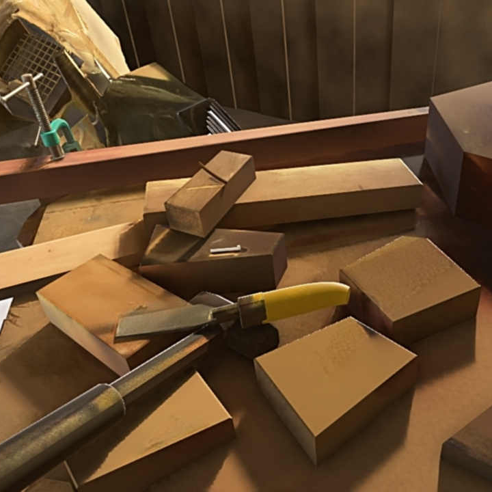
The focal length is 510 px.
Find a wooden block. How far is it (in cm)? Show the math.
Pixel: (208, 204)
Edge pixels: (193, 176), (230, 208)
Size in the image = √((230 - 193)² + (208 - 176)²) = 49 px
Real size ≈ 5.6 cm
Distance from the camera = focal length × real size / size in the image = 510 × 5.6 / 49 = 58.3 cm
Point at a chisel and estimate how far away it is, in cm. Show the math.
Pixel: (262, 313)
Edge pixels: (115, 335), (350, 292)
Size in the image = √((350 - 115)² + (335 - 292)²) = 239 px
Real size ≈ 21.4 cm
Distance from the camera = focal length × real size / size in the image = 510 × 21.4 / 239 = 45.7 cm
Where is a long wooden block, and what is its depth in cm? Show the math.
Pixel: (376, 195)
Edge pixels: (236, 201), (419, 180)
Size in the image = √((419 - 236)² + (201 - 180)²) = 184 px
Real size ≈ 23.3 cm
Distance from the camera = focal length × real size / size in the image = 510 × 23.3 / 184 = 64.6 cm
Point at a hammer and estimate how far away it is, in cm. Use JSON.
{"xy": [43, 446], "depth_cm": 32.4}
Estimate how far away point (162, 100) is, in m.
1.724
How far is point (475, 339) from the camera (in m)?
0.487
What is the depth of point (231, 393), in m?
0.454
